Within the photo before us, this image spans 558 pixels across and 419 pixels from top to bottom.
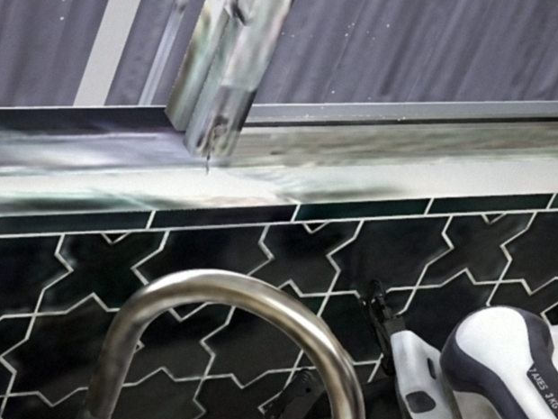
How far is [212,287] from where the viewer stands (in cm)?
173.3

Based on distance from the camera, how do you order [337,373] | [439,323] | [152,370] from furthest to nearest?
1. [439,323]
2. [152,370]
3. [337,373]

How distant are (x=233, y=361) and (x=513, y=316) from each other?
374 mm

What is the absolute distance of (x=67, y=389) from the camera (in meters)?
1.960

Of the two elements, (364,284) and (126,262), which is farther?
(364,284)

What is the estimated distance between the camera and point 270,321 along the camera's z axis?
5.667 ft

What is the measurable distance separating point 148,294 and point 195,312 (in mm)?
204

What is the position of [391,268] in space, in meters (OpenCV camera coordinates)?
(0.113, 0.059, 2.050)

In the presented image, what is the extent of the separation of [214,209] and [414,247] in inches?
10.25

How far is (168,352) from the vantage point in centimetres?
198.8

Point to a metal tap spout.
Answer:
(139, 310)

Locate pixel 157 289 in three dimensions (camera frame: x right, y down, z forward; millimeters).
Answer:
(-105, 69, 1758)

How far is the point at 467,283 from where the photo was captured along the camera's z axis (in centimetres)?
212.4

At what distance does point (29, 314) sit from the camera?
6.109ft

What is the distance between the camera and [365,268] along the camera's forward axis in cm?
203.2

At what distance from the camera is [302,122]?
1.958m

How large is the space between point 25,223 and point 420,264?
467 mm

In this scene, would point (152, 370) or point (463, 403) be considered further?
point (152, 370)
